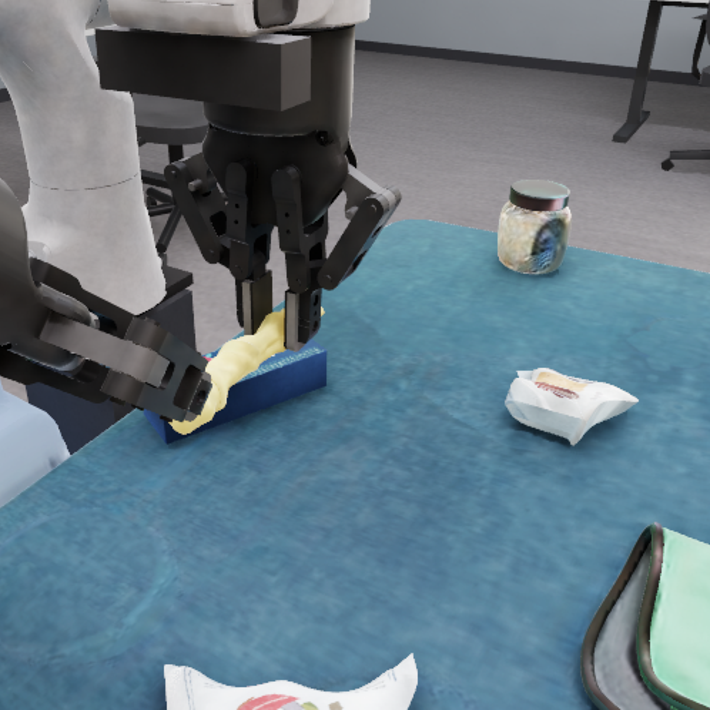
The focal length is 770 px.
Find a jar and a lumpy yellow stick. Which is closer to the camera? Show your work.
Jar: pixel (519, 248), depth: about 90.3 cm
Lumpy yellow stick: pixel (223, 365), depth: about 39.7 cm
Compare the depths: 39.7 < 90.3
Closer: lumpy yellow stick
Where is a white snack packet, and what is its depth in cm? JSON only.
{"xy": [575, 399], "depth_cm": 62.3}
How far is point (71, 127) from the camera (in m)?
0.720
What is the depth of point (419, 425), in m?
0.659
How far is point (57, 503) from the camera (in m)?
0.573
